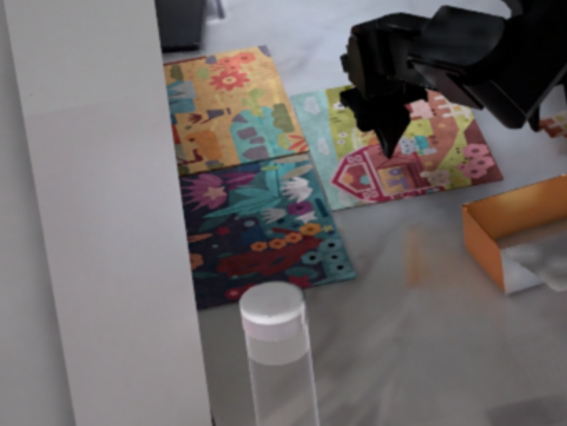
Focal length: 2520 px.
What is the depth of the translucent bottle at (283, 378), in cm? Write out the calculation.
Physical size ≈ 6.9 cm
Opposite edges: (251, 382), (313, 375)
Apparent size = √((313 − 251)² + (382 − 375)²) = 62 px
Depth = focal length × physical size ÷ apparent size = 2520 × 6.9 ÷ 62 = 280.5 cm
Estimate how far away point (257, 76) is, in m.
3.59
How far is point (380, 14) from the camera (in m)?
3.73
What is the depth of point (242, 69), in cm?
361.1
